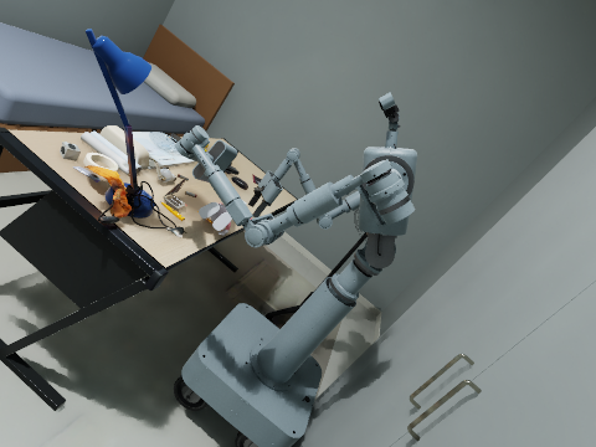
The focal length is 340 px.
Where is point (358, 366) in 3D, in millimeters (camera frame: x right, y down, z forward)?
(271, 639, 1526)

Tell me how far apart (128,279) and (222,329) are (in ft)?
2.029

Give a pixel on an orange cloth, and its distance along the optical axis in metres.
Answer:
(121,198), 1.063 metres

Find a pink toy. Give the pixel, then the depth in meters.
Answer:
(221, 219), 1.292 meters

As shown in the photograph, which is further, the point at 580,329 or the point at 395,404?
the point at 395,404

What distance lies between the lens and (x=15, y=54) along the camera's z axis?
211.8 cm

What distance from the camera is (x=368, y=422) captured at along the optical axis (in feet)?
3.254

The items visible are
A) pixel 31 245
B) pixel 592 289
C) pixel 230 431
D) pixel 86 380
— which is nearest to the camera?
pixel 592 289

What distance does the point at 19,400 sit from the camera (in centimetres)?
123.6

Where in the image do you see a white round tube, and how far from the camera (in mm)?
[106,150], 1294 mm

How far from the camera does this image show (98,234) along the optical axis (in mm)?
1065

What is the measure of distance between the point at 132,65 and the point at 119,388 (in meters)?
1.283

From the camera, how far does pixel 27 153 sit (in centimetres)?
107.9

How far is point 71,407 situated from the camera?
1.310m

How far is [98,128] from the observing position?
2.403m

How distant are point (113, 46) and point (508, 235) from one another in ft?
4.189

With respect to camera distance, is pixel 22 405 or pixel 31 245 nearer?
pixel 31 245

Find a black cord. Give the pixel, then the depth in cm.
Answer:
[176, 230], 119.1 cm

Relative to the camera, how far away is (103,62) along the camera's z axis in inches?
33.50

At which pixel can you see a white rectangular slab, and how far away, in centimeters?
(173,163), 158.4 centimeters

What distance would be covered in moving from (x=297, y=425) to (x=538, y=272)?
1095 mm

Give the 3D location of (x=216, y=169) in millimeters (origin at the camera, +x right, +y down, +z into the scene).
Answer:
(-237, -159, 1017)
